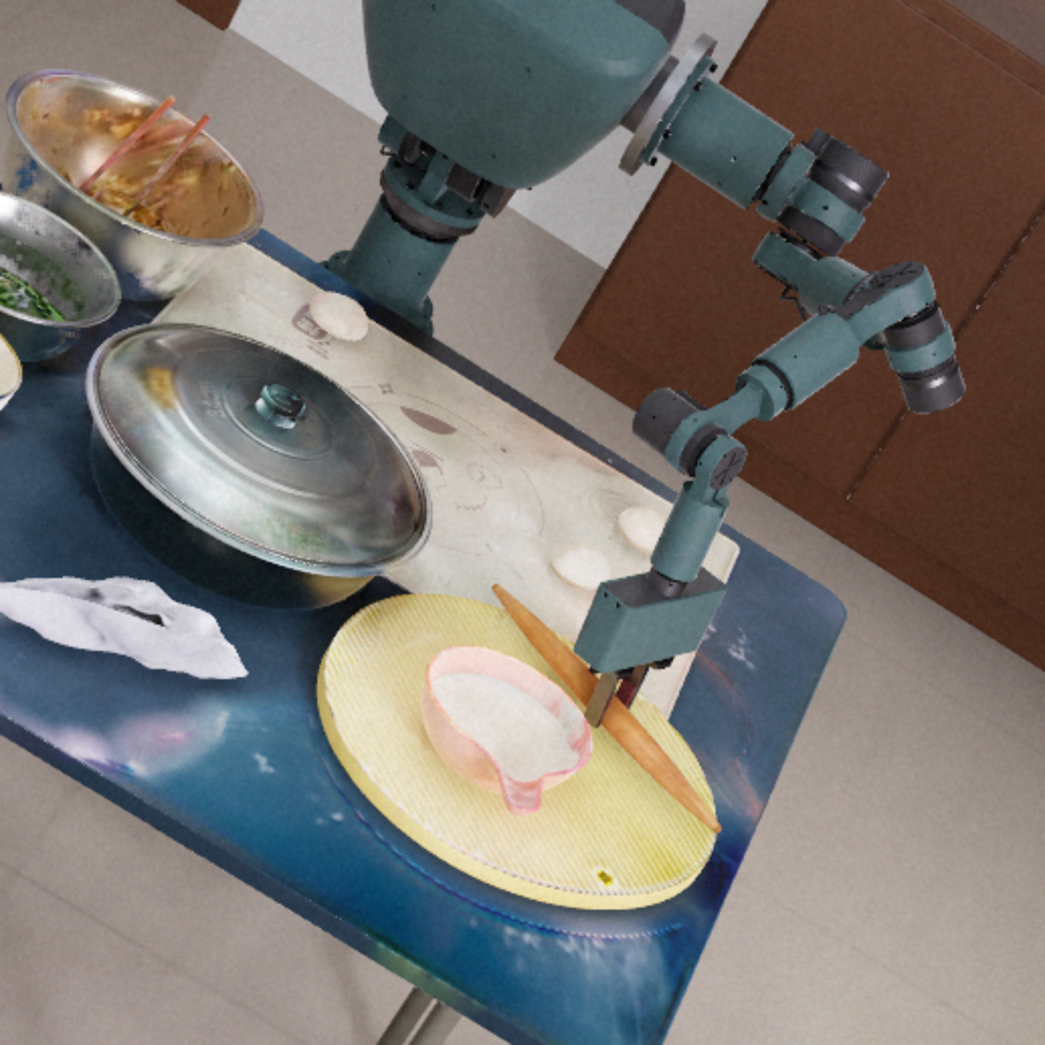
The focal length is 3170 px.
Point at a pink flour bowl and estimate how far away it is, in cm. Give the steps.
Pixel: (478, 696)
Endpoints: (433, 657), (559, 783)
Size in the image = √((559 - 433)² + (783 - 657)²) = 178 px
Physical size ≈ 16.8 cm
Depth = focal length × physical size / size in the image = 3170 × 16.8 / 178 = 299.2 cm
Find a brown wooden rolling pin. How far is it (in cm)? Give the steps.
Pixel: (619, 722)
Endpoints: (608, 709), (718, 832)
Size in the image = √((718 - 608)² + (832 - 709)²) = 165 px
Physical size ≈ 16.1 cm
Depth = focal length × physical size / size in the image = 3170 × 16.1 / 165 = 309.3 cm
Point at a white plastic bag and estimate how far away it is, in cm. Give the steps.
Pixel: (126, 625)
Endpoints: (0, 584), (234, 648)
Size in the image = √((234 - 0)² + (648 - 584)²) = 243 px
Physical size ≈ 20.6 cm
Depth = focal length × physical size / size in the image = 3170 × 20.6 / 243 = 268.7 cm
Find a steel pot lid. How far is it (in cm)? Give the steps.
Pixel: (271, 476)
Endpoints: (95, 364), (424, 528)
Size in the image = √((424 - 95)² + (528 - 364)²) = 368 px
Physical size ≈ 33.5 cm
Depth = focal length × physical size / size in the image = 3170 × 33.5 / 368 = 288.6 cm
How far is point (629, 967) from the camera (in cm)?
281.9
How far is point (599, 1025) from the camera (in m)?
2.734
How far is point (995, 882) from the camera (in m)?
4.814
